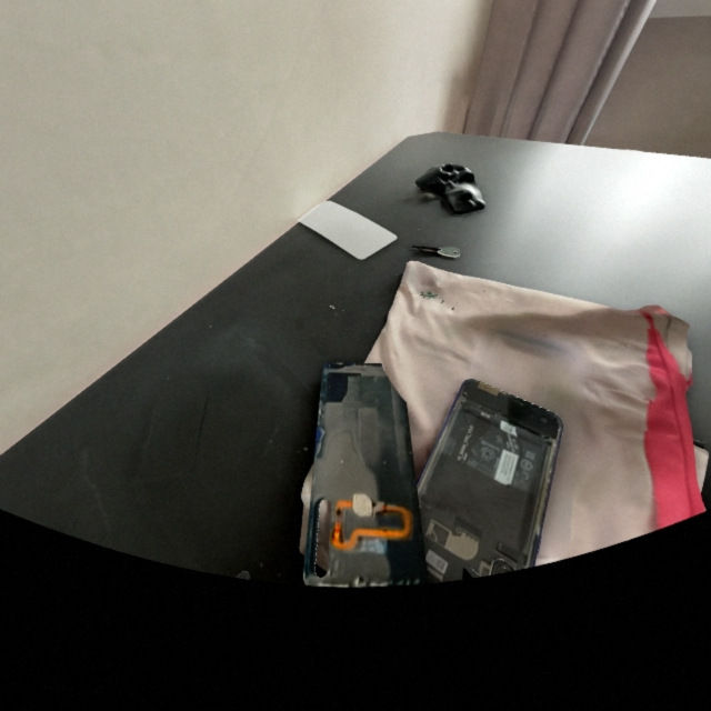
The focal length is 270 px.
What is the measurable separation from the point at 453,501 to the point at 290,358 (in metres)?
0.18

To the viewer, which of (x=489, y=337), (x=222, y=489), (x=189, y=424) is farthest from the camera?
(x=489, y=337)

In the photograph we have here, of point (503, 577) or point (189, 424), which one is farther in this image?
point (189, 424)

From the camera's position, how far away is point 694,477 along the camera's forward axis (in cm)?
17.0

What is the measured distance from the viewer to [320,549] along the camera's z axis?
17.3cm

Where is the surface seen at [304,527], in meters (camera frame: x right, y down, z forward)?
(-0.034, 0.115, 0.181)

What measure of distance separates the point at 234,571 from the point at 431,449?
150mm

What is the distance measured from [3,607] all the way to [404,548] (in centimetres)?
18.3

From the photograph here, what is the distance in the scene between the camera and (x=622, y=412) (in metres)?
0.21

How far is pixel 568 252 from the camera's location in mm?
331

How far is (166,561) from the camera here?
0.18m

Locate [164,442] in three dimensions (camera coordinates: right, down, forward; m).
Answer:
(-0.157, 0.072, 0.224)

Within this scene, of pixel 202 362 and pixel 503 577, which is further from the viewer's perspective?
pixel 202 362

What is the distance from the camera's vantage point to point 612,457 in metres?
0.19

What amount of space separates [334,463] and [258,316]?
190 millimetres

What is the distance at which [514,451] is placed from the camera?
0.624ft

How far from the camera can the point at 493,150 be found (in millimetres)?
525
